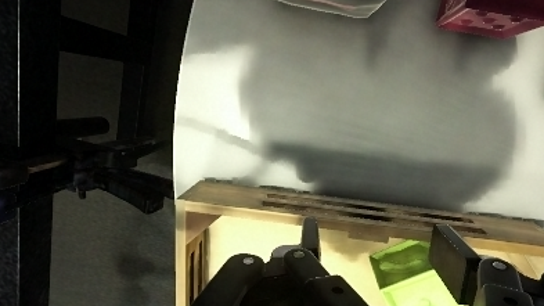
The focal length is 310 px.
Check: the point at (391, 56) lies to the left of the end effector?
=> Nope
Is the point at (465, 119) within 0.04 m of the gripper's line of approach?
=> Nope
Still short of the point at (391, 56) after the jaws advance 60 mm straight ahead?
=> Yep
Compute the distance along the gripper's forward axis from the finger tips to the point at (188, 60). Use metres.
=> 0.116 m
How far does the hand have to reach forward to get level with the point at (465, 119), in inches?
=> 4.5 in
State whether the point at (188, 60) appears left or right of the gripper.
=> Left
